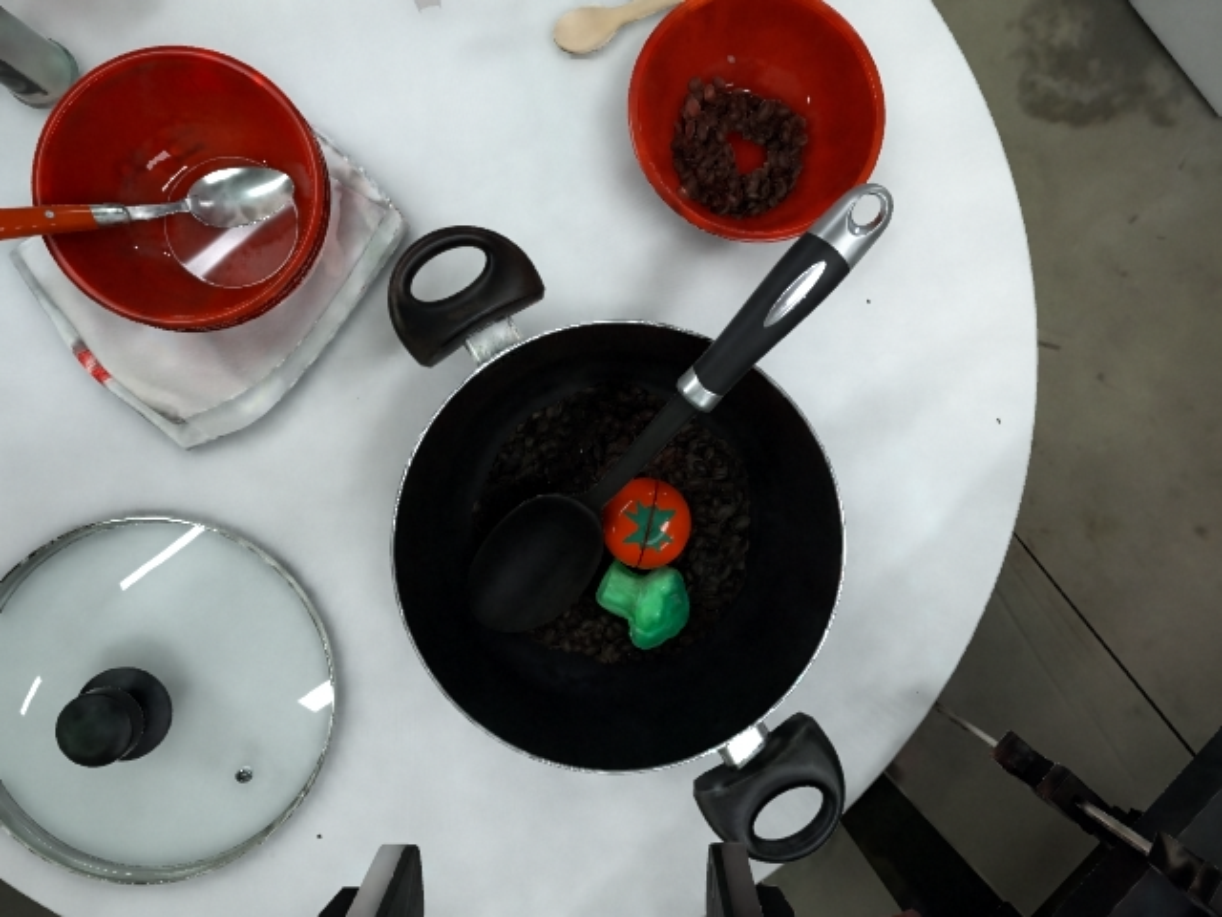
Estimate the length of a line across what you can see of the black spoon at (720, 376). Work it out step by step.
Real size ≈ 34.1 cm
Edge pixels: (477, 620), (893, 204)
Size in the image = √((893 − 477)² + (620 − 204)²) = 588 px
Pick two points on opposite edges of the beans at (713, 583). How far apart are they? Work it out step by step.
Real size ≈ 4.1 cm
Edge pixels: (709, 609), (719, 552)
Size in the image = √((719 − 709)² + (609 − 552)²) = 58 px
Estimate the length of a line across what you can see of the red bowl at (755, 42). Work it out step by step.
Real size ≈ 16.1 cm
Edge pixels: (628, 121), (885, 121)
Size in the image = 885 − 628 = 257 px
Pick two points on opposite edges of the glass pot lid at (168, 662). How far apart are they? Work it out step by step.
Real size ≈ 24.4 cm
Edge pixels: (168, 515), (168, 882)
Size in the image = 882 − 515 = 367 px
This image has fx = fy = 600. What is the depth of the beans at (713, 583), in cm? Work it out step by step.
Depth = focal length × real size / size in the image = 600 × 4.1 / 58 = 42.4 cm
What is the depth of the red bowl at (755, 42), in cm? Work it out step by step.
Depth = focal length × real size / size in the image = 600 × 16.1 / 257 = 37.6 cm
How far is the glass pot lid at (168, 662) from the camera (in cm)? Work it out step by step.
Depth = focal length × real size / size in the image = 600 × 24.4 / 367 = 39.9 cm
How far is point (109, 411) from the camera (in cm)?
40.8
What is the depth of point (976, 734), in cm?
41.1
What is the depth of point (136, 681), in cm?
37.6
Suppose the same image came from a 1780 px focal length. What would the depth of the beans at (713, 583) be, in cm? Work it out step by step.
Depth = focal length × real size / size in the image = 1780 × 4.1 / 58 = 125.8 cm
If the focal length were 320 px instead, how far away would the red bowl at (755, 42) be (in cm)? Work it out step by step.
Depth = focal length × real size / size in the image = 320 × 16.1 / 257 = 20.0 cm
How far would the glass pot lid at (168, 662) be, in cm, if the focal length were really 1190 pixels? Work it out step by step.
Depth = focal length × real size / size in the image = 1190 × 24.4 / 367 = 79.1 cm
